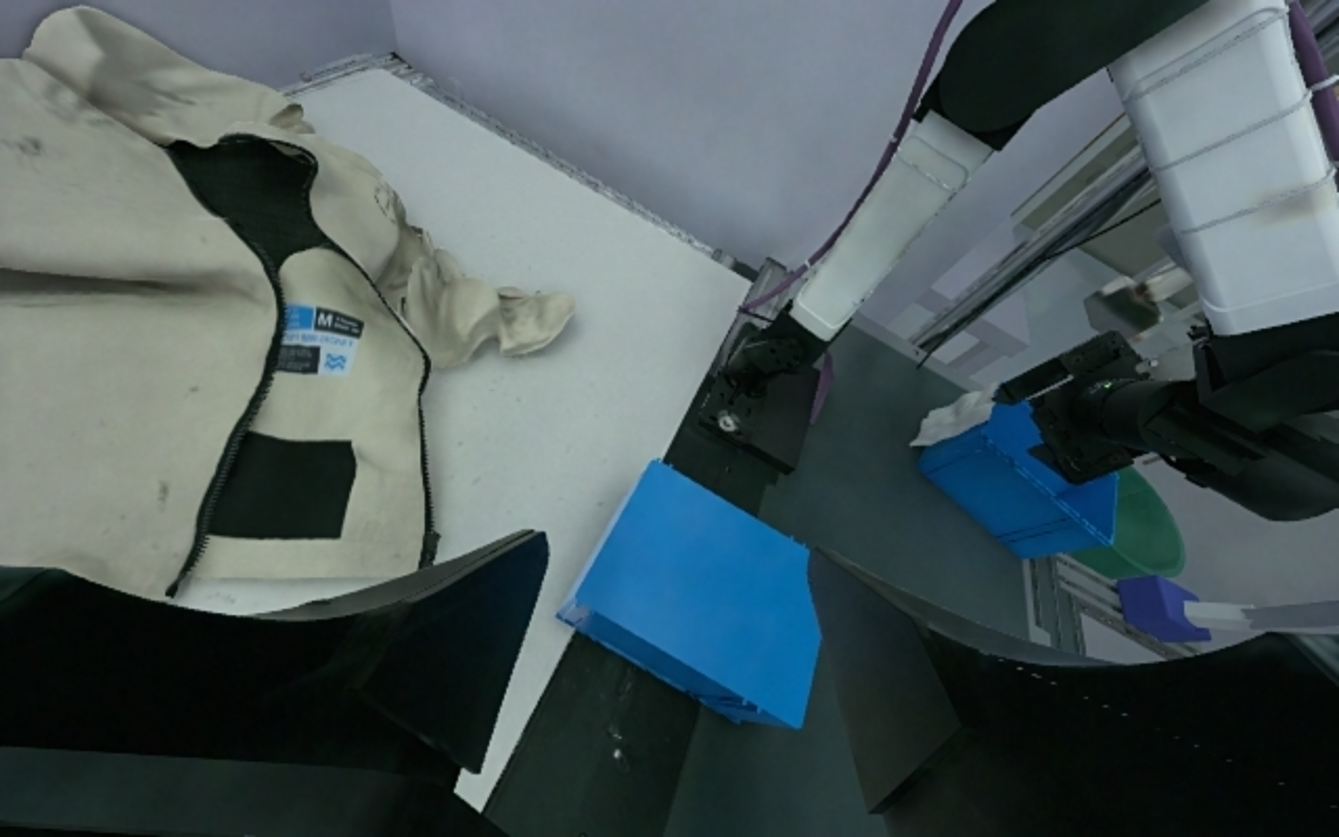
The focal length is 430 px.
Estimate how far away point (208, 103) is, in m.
0.503
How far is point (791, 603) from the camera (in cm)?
35.5
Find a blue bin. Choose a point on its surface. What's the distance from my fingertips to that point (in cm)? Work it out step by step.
Where the fingertips would meet: pixel (675, 536), depth ≈ 14.1 cm
Blue bin: pixel (737, 574), depth ≈ 35.2 cm
Forward = object depth - fingertip depth = 35.2 - 14.1 = 21.1 cm
Right of the fingertips ≈ 5.4 cm
Down from the fingertips ≈ 9.0 cm
Total distance = √(forward² + right² + down²) = √(21.1² + 5.4² + 9.0²) = 23.6 cm
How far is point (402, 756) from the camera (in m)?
0.084
